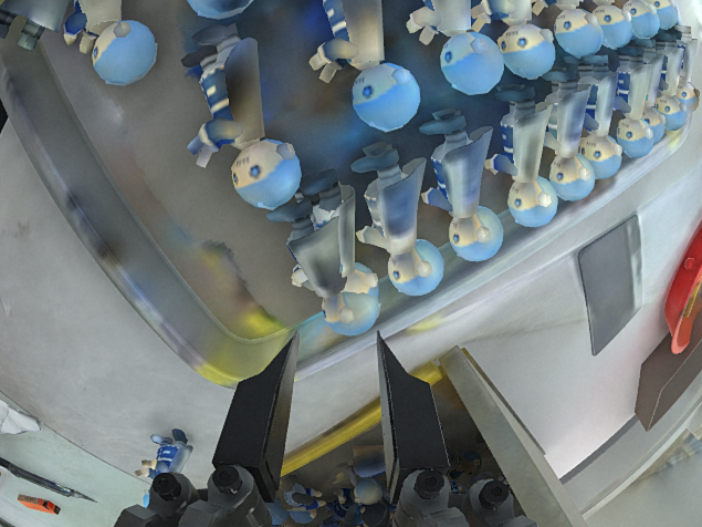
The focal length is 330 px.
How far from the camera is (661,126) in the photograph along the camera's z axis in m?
0.119

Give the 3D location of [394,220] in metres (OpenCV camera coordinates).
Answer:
(0.015, -0.015, 0.114)

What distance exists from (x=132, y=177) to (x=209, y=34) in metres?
0.069

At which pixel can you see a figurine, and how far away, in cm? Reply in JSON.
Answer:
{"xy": [356, 274], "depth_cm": 13.2}

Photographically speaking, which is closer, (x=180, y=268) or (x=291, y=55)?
(x=291, y=55)

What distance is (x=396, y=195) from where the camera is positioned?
10.6 cm

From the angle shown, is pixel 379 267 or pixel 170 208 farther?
pixel 379 267

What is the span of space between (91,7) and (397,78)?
10.7 cm

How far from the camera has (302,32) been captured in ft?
0.338

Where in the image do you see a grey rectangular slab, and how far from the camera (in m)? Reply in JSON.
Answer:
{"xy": [619, 293], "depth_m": 0.217}

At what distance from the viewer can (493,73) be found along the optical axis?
9.5 centimetres

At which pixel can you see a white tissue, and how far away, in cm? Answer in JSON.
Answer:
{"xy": [18, 421], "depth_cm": 15.1}

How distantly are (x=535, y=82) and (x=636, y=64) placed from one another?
61 millimetres

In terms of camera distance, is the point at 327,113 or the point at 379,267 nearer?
the point at 327,113

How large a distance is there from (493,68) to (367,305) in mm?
100

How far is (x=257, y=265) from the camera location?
14.2cm

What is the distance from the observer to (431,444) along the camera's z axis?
6.5 centimetres

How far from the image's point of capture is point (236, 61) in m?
0.080

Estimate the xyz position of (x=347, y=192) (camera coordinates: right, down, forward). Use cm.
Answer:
(-0.1, -2.6, 12.0)

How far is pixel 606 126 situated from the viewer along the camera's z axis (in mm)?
116
